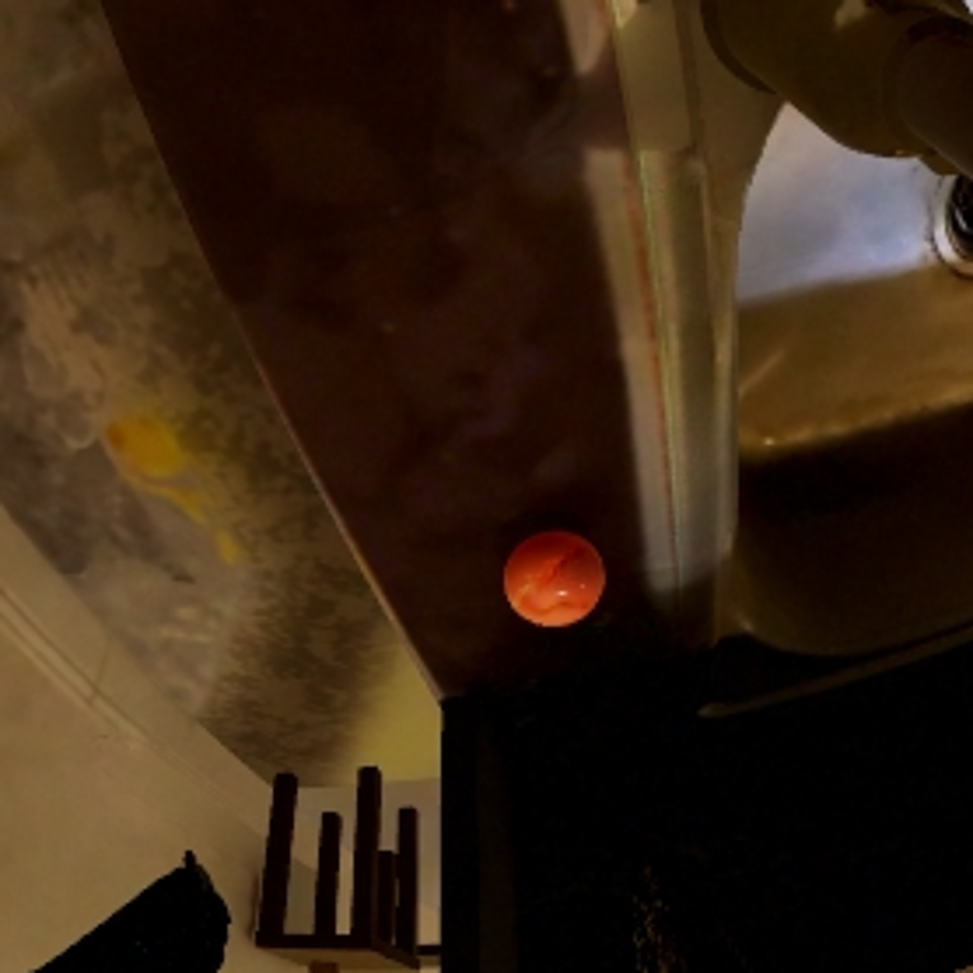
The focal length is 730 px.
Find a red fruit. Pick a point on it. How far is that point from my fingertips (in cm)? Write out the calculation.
Where the fingertips would meet: pixel (425, 904), depth ≈ 8.7 cm
Red fruit: pixel (537, 575), depth ≈ 26.8 cm
Ahead = object depth - fingertip depth = 26.8 - 8.7 = 18.1 cm
Right of the fingertips ≈ 3.1 cm
Down from the fingertips ≈ -0.5 cm
Total distance = sqrt(ahead^2 + right^2 + down^2) = sqrt(18.1^2 + 3.1^2 + (-0.5)^2) = 18.4 cm
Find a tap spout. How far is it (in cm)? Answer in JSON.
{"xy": [873, 19], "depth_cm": 10.8}
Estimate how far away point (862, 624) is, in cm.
39.4
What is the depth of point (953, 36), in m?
0.097
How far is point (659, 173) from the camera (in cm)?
20.0
